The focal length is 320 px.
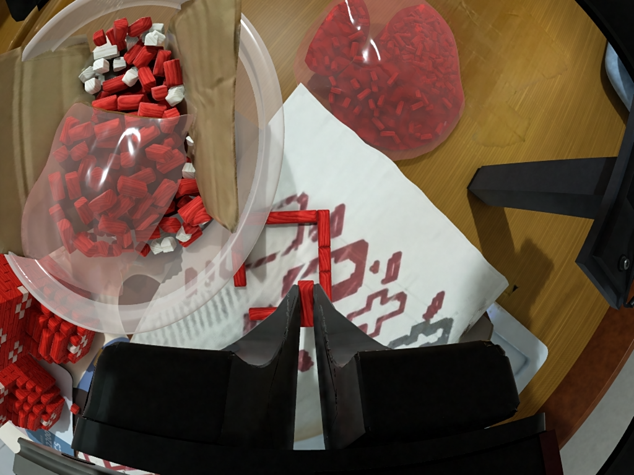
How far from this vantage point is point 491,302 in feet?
0.694

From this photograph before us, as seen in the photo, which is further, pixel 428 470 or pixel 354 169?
pixel 354 169

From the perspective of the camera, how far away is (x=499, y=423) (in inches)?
25.22

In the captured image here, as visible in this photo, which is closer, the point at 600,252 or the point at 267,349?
the point at 267,349

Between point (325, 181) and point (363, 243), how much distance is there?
0.046 metres

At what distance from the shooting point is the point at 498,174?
0.457 metres

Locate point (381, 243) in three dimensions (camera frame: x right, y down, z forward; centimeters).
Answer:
(4.1, 0.4, 20.2)

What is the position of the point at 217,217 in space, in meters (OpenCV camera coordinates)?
(-0.051, -0.010, 0.159)

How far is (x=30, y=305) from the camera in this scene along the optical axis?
0.506ft

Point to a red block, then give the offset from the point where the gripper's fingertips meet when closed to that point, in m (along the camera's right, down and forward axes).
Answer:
(173, 78), offset (-0.074, -0.107, 0.005)

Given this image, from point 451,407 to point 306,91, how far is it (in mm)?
191

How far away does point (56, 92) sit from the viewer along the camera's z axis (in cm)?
13.3

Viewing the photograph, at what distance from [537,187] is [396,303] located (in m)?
0.291

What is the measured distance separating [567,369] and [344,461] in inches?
38.18

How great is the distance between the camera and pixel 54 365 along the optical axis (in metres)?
0.205

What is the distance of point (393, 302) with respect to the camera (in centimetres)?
21.0

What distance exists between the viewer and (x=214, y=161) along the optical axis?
147 millimetres

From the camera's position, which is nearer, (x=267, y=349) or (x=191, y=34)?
(x=267, y=349)
